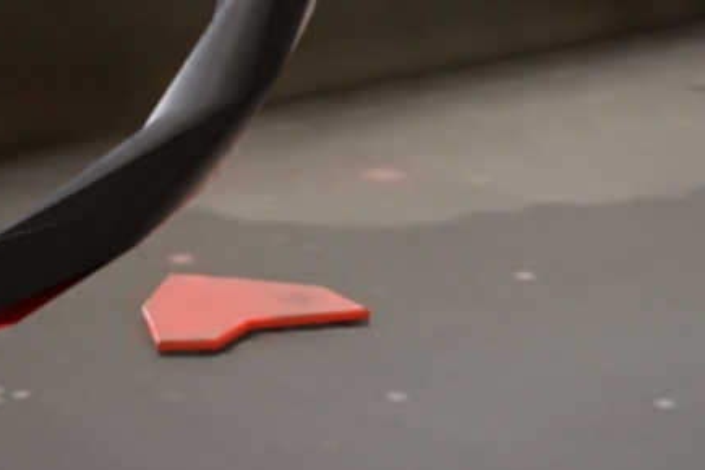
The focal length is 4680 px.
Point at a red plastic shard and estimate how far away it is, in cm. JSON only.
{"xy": [167, 321], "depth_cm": 54.8}
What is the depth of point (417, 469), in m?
0.52
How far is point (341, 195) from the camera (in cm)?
58.4
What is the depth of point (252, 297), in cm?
55.4
